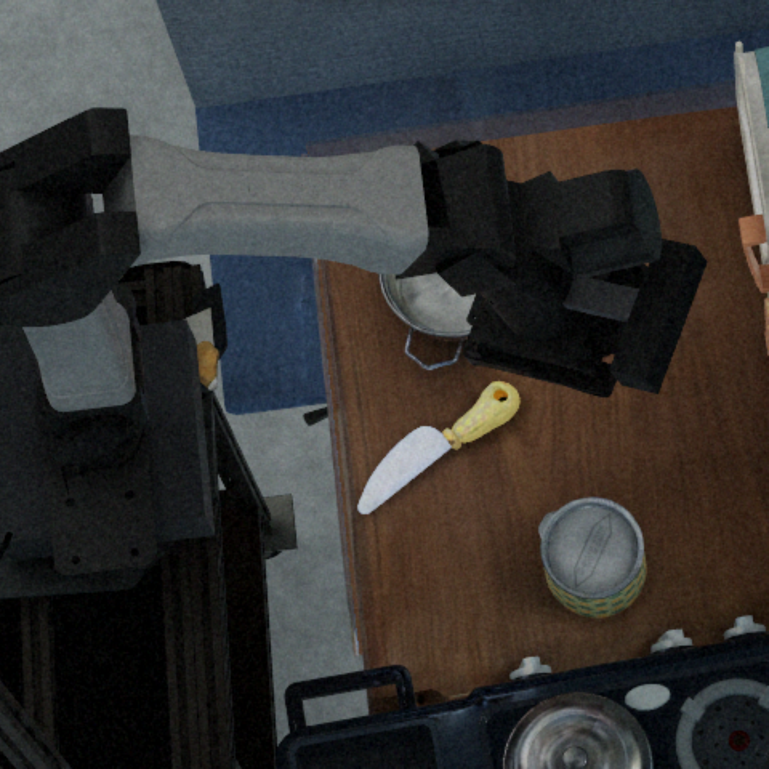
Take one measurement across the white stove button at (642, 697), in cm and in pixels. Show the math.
True size ≈ 2.8 cm
Edges: (624, 697), (669, 697)
Size in pixels = 669 − 624 = 45 px
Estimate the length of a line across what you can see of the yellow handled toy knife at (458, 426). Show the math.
True size ≈ 12.2 cm
Edges: (363, 490), (515, 389)
Size in pixels = √((515 − 363)² + (490 − 389)²) = 182 px
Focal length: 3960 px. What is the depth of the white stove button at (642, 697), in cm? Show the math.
Depth = focal length × true size / size in pixels = 3960 × 2.8 / 45 = 246.4 cm
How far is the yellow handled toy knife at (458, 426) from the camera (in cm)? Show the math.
Depth = focal length × true size / size in pixels = 3960 × 12.2 / 182 = 265.5 cm
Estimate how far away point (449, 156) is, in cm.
232.8
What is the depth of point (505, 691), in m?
2.55
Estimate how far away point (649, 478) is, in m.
2.63
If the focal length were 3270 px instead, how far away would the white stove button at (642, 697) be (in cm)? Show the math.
Depth = focal length × true size / size in pixels = 3270 × 2.8 / 45 = 203.5 cm
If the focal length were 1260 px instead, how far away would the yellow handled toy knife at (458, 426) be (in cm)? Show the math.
Depth = focal length × true size / size in pixels = 1260 × 12.2 / 182 = 84.5 cm
